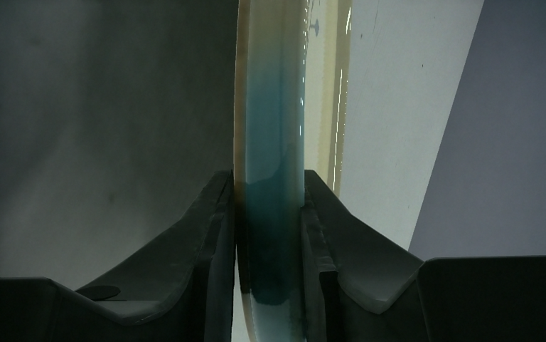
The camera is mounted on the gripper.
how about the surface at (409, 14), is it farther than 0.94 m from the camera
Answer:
No.
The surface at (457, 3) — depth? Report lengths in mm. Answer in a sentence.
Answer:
The surface at (457, 3) lies at roughly 606 mm from the camera.
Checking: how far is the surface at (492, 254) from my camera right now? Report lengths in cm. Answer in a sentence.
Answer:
The surface at (492, 254) lies at roughly 66.1 cm from the camera.
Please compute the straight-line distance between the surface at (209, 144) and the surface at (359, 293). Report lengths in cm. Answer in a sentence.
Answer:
The distance from the surface at (209, 144) to the surface at (359, 293) is 17.3 cm.
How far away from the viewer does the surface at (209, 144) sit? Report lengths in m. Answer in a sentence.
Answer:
The surface at (209, 144) has a depth from the camera of 0.232 m.
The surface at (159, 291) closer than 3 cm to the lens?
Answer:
No.
